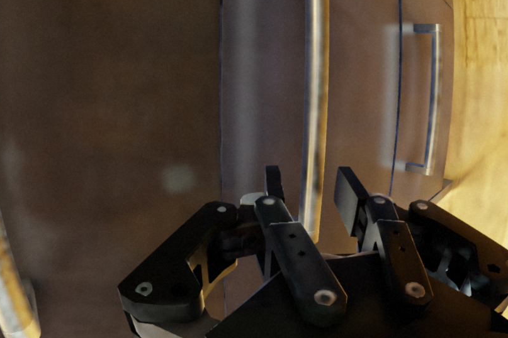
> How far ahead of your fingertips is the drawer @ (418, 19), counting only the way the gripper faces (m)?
about 0.197 metres
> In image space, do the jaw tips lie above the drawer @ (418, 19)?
no
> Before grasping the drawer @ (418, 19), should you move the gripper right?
yes
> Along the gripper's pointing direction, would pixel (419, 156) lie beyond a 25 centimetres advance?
no
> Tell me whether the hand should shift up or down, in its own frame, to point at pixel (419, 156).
down
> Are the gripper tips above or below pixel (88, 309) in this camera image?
above
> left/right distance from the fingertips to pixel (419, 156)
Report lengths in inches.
right 7.4 inches
